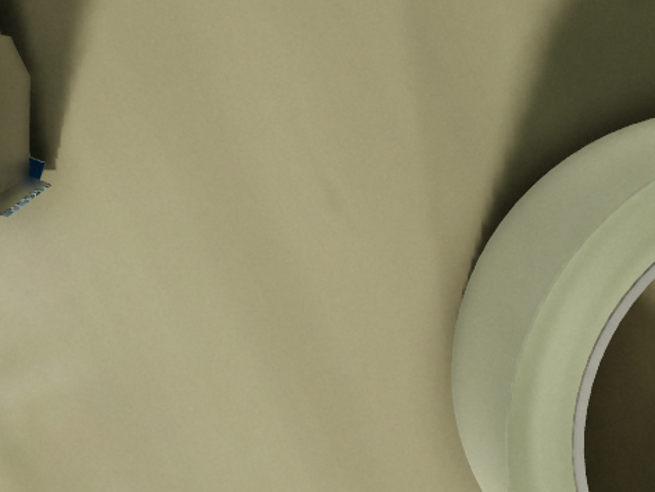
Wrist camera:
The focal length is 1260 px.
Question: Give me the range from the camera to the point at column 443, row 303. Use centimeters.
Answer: Maybe 25.3 cm.

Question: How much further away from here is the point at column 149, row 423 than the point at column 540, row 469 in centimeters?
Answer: It's 4.4 cm farther away.

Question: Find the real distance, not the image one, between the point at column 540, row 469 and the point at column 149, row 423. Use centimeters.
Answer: ~8.3 cm

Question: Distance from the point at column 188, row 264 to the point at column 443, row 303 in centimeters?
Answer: ~5.1 cm

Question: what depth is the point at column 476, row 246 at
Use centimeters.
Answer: 25.2 cm, roughly.

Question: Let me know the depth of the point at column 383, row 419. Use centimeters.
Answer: I'd estimate 25.6 cm.

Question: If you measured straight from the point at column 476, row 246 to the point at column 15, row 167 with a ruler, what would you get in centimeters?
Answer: It's about 9.1 cm.

